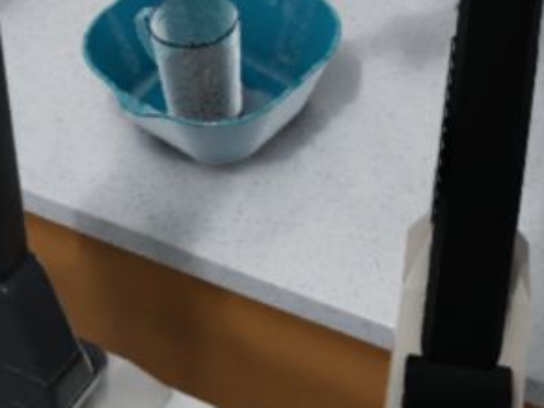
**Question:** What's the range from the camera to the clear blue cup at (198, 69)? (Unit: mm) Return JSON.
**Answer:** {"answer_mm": 1109}

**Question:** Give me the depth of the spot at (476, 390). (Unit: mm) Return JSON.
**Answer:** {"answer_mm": 769}

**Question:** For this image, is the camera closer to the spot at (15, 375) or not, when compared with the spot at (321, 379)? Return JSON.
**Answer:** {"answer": true}

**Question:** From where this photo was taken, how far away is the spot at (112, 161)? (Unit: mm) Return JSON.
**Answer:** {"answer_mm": 1165}

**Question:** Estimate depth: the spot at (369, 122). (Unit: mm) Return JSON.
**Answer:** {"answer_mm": 1180}

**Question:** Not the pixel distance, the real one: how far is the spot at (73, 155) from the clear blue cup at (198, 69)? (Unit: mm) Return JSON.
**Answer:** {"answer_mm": 159}

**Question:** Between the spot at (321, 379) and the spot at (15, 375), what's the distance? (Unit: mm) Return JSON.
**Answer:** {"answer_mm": 356}

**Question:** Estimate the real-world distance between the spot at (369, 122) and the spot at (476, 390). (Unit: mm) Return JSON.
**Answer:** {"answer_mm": 455}

